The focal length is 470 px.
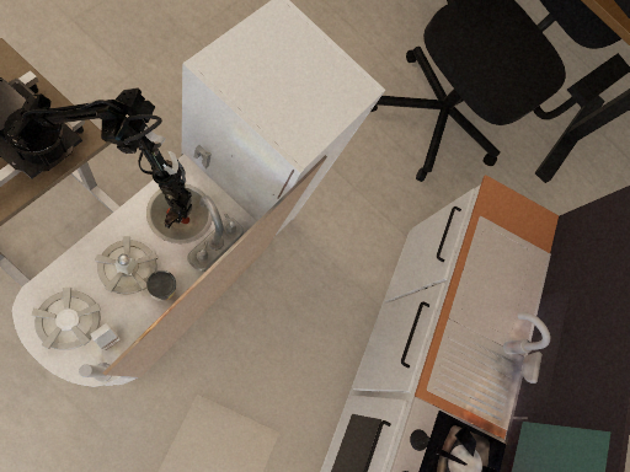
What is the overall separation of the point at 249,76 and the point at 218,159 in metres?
0.248

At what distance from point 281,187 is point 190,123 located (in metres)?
0.276

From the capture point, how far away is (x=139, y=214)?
1.162 m

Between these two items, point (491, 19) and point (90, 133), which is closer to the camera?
point (90, 133)

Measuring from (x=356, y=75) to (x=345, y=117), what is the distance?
0.110m

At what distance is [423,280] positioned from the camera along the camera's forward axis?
4.929 ft

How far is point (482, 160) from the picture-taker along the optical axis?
84.14 inches

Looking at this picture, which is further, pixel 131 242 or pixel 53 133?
pixel 131 242

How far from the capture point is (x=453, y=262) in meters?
1.390

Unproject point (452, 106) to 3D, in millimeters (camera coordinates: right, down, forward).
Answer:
(584, -553, 1991)

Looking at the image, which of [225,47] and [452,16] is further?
[452,16]

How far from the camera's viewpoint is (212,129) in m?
1.019

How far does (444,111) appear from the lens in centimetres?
200.2

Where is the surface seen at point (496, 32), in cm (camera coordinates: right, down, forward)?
(66.3, -74.4, 170.8)

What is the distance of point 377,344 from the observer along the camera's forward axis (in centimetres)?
161.7

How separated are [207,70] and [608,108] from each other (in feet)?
6.323

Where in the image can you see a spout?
(214,214)

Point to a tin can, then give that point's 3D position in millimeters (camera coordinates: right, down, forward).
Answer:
(160, 288), at (-354, 120, 1072)

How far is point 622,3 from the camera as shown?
152.1cm
